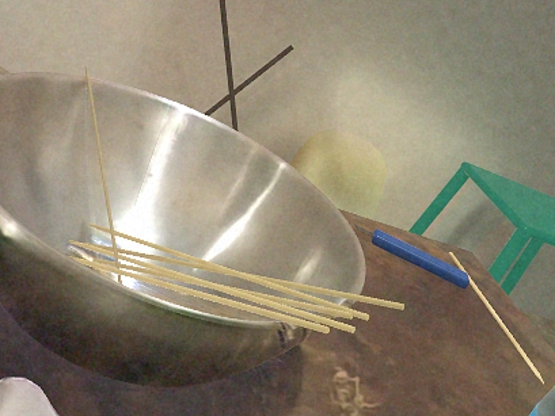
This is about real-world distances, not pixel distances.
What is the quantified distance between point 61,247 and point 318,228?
0.552ft

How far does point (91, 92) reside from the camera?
0.473 metres

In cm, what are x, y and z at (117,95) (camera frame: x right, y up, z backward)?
(-10.9, 7.7, -49.6)

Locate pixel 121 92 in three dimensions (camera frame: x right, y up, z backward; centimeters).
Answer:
(-10.6, 7.9, -49.7)

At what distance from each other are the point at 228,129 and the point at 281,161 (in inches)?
1.79

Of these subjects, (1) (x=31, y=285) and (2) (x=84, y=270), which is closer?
(2) (x=84, y=270)

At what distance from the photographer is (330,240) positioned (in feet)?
1.561

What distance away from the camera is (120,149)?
0.508 m

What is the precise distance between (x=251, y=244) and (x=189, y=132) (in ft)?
0.305

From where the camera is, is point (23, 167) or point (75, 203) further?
point (75, 203)

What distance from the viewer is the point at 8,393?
0.307 m

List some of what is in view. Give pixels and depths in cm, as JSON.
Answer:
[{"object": "blue rectangular block", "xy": [407, 251], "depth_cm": 73.0}]

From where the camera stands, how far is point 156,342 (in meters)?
0.327

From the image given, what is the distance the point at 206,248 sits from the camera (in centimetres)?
51.7

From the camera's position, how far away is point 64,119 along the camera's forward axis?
0.477m

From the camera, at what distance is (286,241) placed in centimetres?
49.9

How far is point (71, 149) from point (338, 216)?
0.602 feet
